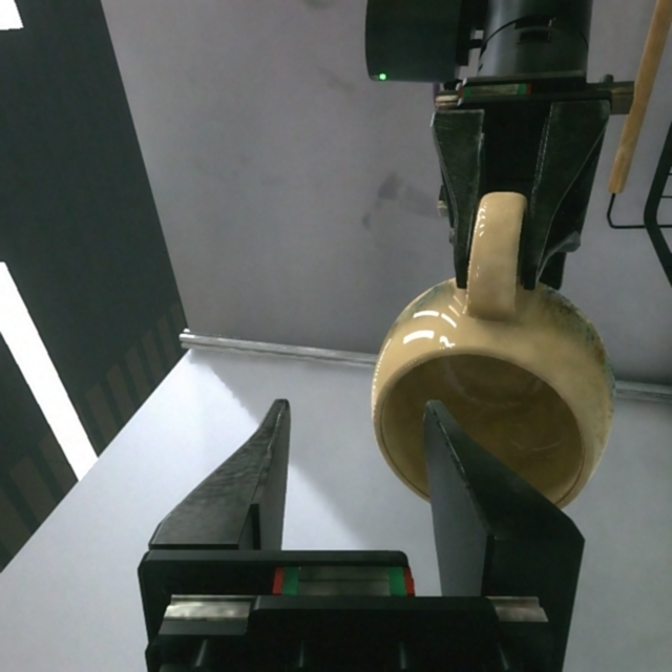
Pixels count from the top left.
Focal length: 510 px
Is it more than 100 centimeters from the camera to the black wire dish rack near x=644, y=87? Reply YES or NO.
NO.

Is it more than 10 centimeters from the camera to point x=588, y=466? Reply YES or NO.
YES.

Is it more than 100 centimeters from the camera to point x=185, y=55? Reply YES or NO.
NO.

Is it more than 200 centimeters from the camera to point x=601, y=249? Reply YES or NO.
NO.

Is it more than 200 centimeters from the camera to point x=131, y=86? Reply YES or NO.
NO.

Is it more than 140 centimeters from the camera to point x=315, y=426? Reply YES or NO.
NO.

